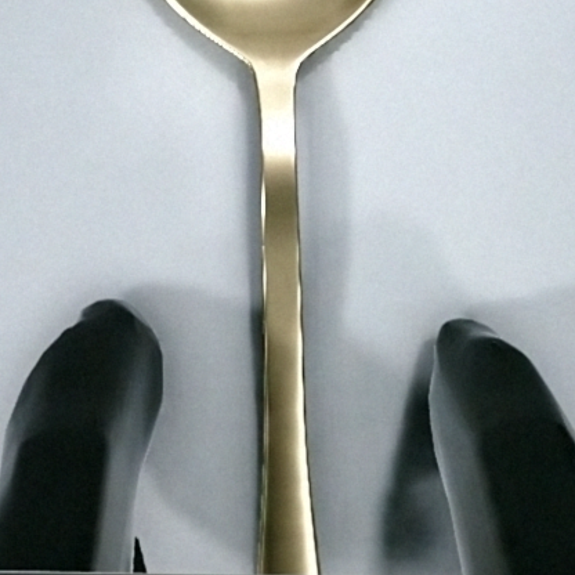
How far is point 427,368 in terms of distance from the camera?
139 millimetres

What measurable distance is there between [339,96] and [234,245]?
0.03 meters

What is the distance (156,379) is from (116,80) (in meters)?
0.04

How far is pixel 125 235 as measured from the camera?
135mm

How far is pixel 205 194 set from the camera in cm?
13.4

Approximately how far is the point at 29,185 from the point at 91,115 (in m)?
0.01

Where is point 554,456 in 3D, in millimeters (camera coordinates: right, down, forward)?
(28, 18, 103)

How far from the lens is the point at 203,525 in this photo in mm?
140

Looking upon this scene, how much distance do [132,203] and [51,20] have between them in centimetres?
2.9

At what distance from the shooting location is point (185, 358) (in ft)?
0.45

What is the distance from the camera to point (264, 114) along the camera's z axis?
4.91 inches

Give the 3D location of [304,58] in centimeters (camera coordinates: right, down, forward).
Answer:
(0.2, -3.1, 12.6)

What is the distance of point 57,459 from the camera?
0.333ft

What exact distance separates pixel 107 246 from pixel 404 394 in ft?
0.16

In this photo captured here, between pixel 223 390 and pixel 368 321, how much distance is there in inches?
0.92

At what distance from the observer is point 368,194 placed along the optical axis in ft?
0.44

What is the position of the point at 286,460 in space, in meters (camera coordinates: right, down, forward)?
(0.000, 0.024, 0.134)

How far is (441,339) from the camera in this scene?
12.9 centimetres
